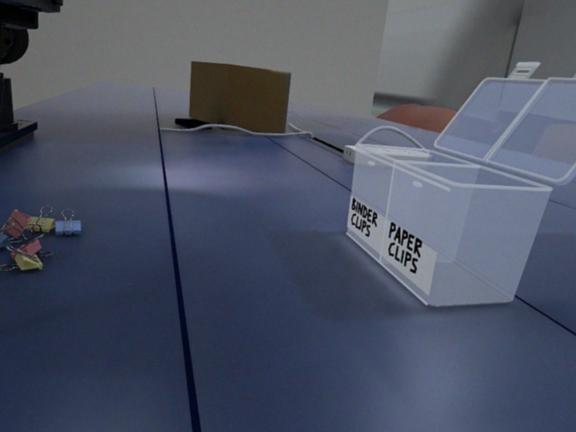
> Is the pink binder clip at pixel x=16, y=231 further away from the camera than the yellow binder clip at pixel x=22, y=261?
Yes.
> Going by depth from the camera, is pixel x=24, y=295 the nearer one relative to pixel x=206, y=269?
Yes.
> is the camera less than 0.4 m away from pixel x=531, y=364
Yes.
> Is it pixel x=3, y=192 or pixel x=434, y=412 that's farther from the camera?
Pixel x=3, y=192.
> Give me the range from the camera to pixel x=10, y=97.
Approximately 0.512 m.
